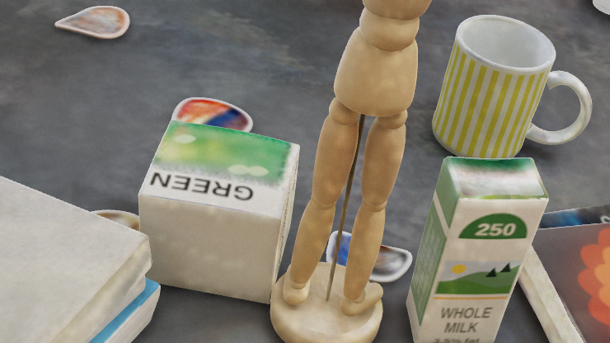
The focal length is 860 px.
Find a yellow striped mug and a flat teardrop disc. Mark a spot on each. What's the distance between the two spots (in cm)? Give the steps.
Yellow striped mug: at (481, 122), depth ≈ 67.3 cm
Flat teardrop disc: at (88, 22), depth ≈ 73.8 cm
Difference in the image plane ≈ 34.5 cm
Depth difference = 73.8 − 67.3 = 6.5 cm
Total distance = √(difference in the image plane² + depth difference²) = √(34.5² + 6.5²) = 35.1 cm
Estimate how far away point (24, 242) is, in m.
0.452
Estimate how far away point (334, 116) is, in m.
0.426
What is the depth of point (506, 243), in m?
0.492
